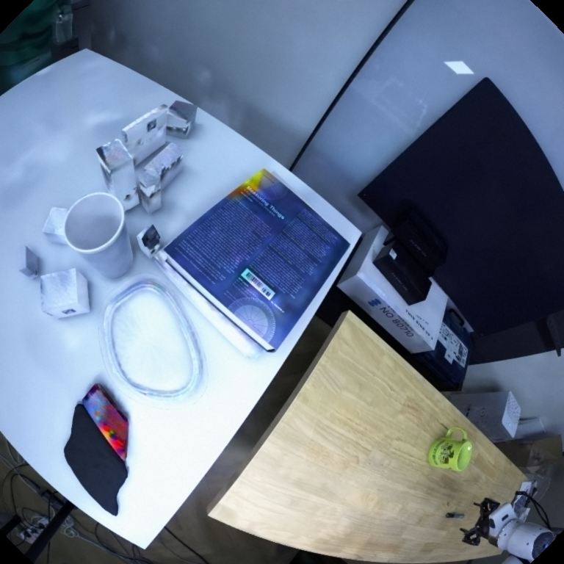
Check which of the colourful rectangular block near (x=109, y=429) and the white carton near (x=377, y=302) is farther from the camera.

The white carton is farther.

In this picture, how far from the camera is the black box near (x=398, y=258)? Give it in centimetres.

Around 74.9 cm.

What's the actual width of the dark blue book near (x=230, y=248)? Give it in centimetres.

It's about 21.1 cm across.

